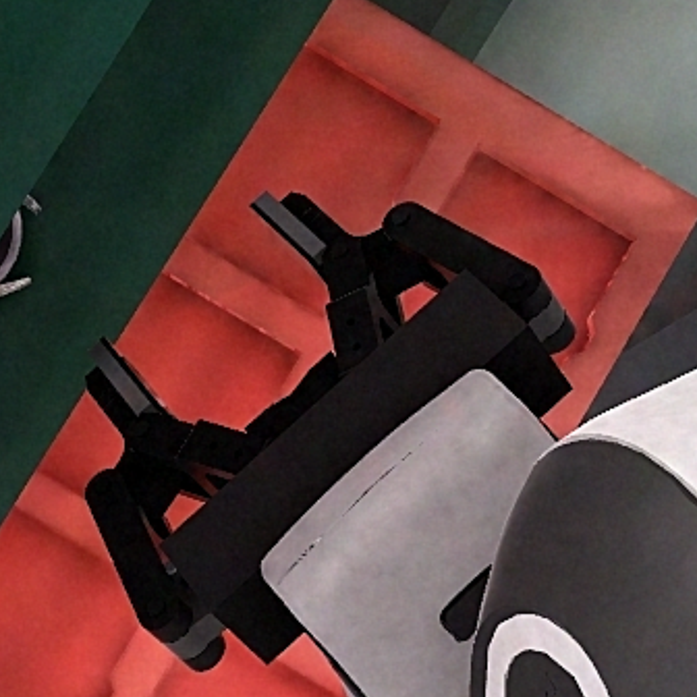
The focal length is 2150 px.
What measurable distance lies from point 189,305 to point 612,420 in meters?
0.486

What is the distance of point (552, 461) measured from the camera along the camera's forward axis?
1.215 feet

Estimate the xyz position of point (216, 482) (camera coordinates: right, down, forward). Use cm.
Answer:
(-3.5, 3.6, 57.3)

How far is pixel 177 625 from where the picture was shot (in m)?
0.543

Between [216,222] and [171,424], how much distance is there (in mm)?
272

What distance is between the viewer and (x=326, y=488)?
45.3cm

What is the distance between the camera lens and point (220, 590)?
45.1cm

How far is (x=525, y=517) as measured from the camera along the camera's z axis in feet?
1.210

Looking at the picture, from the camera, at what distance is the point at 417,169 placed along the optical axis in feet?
2.759

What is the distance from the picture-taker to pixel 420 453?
0.433 m

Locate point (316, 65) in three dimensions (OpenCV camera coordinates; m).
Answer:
(-0.013, -0.111, 0.854)

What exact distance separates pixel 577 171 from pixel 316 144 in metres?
0.103

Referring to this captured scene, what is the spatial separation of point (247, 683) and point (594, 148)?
248 millimetres

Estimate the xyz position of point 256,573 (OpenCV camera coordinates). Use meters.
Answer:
(-0.019, 0.047, 0.449)

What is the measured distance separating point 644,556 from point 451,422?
3.91 inches

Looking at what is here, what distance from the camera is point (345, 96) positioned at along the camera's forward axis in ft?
2.798

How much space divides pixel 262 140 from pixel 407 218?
27.6cm

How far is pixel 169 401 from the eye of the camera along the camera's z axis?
2.740ft
